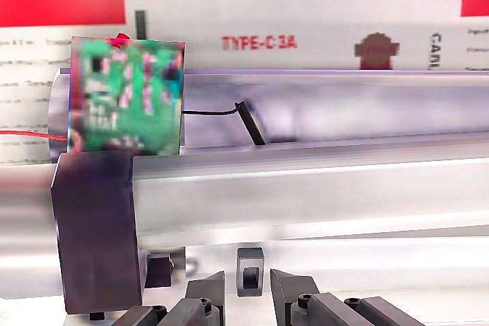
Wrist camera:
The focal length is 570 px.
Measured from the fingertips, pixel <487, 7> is 0.155 meters away.
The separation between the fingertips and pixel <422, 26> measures 0.131 meters.
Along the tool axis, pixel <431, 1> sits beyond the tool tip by 0.020 meters.
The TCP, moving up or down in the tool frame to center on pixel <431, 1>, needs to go 0.114 meters up.
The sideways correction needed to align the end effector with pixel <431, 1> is 0.079 meters to the right.
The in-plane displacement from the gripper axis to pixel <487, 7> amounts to 0.104 meters to the right and 0.112 meters up.
